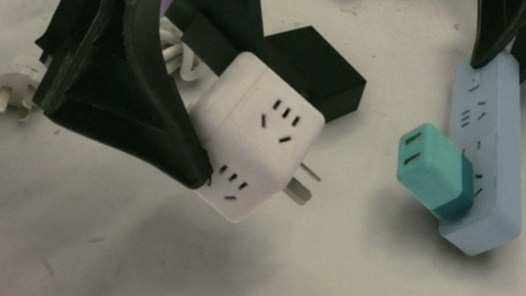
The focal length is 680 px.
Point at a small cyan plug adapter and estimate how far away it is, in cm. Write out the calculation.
Position in the image: (430, 175)
Edge pixels: (400, 137), (470, 207)
Size in pixels = √((470 - 400)² + (207 - 137)²) = 99 px
Real size ≈ 6.0 cm
Distance from the camera = focal length · real size / size in pixels = 680 · 6.0 / 99 = 41.2 cm
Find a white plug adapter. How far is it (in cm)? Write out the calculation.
Position in the image: (243, 132)
Edge pixels: (206, 201), (299, 94)
Size in pixels = √((299 - 206)² + (201 - 94)²) = 142 px
Real size ≈ 7.2 cm
Distance from the camera = focal length · real size / size in pixels = 680 · 7.2 / 142 = 34.5 cm
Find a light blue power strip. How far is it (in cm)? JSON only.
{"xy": [488, 219], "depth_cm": 39.9}
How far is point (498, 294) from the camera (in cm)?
41.4
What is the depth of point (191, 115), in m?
0.319
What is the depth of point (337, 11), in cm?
59.8
